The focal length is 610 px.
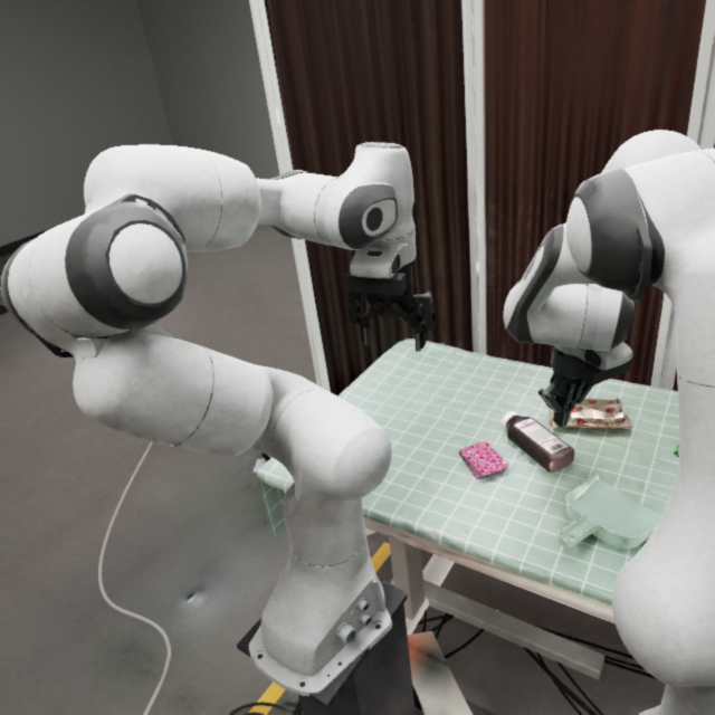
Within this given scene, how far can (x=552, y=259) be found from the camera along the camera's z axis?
2.455ft

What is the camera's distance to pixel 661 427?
4.033 feet

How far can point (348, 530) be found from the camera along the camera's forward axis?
2.666 ft

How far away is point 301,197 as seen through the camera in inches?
33.48

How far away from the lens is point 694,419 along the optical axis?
47.4cm

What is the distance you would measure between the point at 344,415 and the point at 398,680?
577mm

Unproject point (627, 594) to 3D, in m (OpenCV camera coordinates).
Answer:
(0.219, 0.193, 0.493)

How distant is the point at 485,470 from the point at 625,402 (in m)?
0.393

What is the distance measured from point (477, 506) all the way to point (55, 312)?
2.626ft

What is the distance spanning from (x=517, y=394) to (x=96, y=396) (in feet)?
3.365

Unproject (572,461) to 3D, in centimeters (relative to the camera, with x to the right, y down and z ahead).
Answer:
(40.8, 19.8, 115.3)

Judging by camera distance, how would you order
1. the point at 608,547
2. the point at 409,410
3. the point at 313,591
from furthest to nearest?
the point at 409,410 > the point at 608,547 > the point at 313,591

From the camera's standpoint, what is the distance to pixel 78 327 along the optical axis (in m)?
0.540

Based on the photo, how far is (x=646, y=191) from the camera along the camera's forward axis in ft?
1.622

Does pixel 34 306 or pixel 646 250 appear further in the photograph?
pixel 34 306

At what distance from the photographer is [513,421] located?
4.036 feet

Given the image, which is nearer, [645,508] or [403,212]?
[403,212]

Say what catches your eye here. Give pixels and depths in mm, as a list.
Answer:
- dark brown bottle (528, 431): 1197 mm
- light green dustpan (610, 525): 1017 mm
